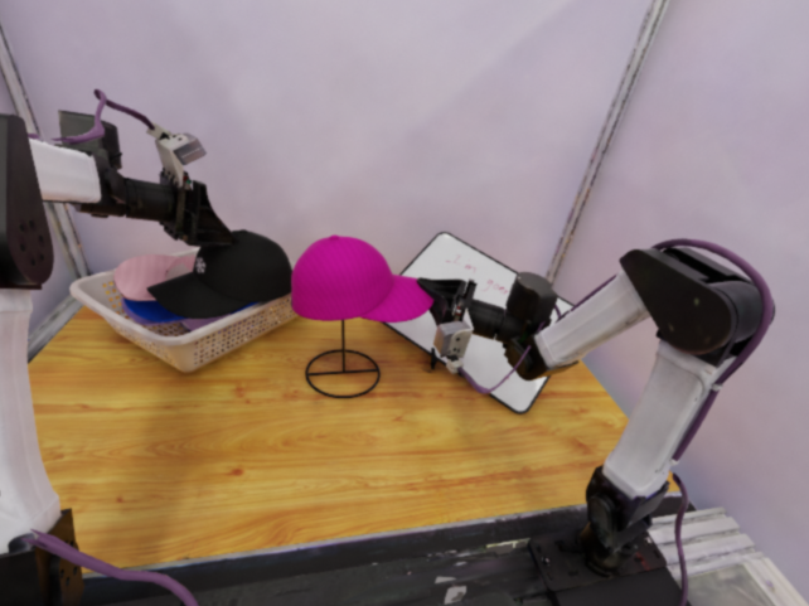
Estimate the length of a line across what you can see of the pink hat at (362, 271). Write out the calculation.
True size ~ 13.3 cm
Edge pixels: (361, 318), (363, 240)
Size in pixels = sqrt((363 - 361)**2 + (318 - 240)**2) = 78 px
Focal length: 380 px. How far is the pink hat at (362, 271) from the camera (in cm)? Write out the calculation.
Distance = focal length * true size / size in pixels = 380 * 13.3 / 78 = 64.8 cm
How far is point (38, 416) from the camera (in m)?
0.56
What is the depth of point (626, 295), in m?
0.42
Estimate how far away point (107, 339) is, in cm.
70.5
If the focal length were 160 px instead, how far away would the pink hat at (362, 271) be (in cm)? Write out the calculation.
Distance = focal length * true size / size in pixels = 160 * 13.3 / 78 = 27.3 cm
